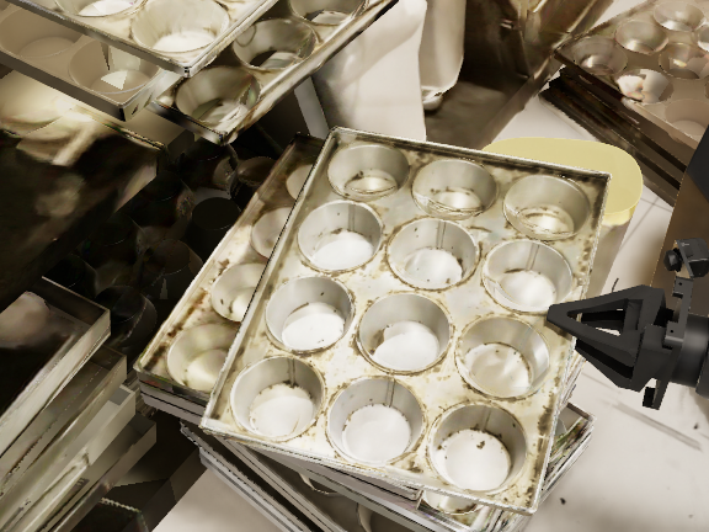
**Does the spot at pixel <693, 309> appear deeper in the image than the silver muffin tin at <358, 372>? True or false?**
True.

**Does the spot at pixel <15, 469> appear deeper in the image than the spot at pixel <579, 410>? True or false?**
False.

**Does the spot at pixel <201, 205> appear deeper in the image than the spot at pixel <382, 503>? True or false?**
True.

